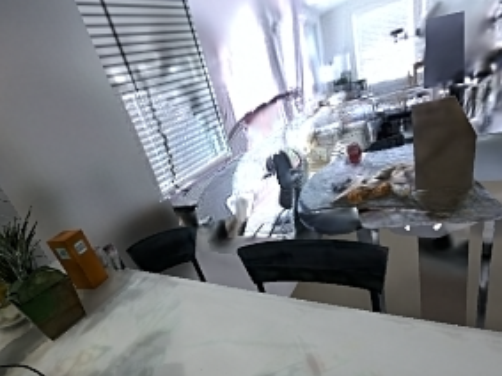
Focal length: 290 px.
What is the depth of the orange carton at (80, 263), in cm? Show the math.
True size ≈ 23.4 cm
Endpoints: (61, 232), (97, 289)
Size in the image = √((97 − 61)² + (289 − 232)²) = 67 px
Distance from the camera = focal length × true size ÷ size in the image = 290 × 23.4 ÷ 67 = 101.3 cm
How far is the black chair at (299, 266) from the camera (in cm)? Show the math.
True size ≈ 42.0 cm
Endpoints: (239, 258), (384, 279)
Size in the image = √((384 − 239)² + (279 − 258)²) = 147 px
Distance from the camera = focal length × true size ÷ size in the image = 290 × 42.0 ÷ 147 = 82.9 cm
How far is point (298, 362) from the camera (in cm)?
54.2
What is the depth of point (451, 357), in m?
0.471
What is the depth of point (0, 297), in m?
0.889
